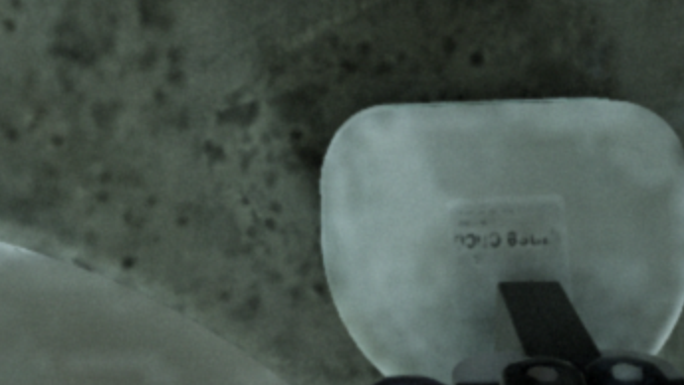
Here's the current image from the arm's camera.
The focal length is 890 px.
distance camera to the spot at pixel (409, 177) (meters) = 0.186
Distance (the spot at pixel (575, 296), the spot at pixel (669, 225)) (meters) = 0.025
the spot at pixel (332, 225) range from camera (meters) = 0.185
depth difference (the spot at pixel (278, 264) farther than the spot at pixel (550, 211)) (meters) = 0.041
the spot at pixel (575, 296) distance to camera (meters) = 0.183
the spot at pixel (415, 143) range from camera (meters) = 0.187
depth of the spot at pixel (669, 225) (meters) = 0.184
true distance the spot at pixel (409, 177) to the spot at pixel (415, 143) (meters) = 0.007
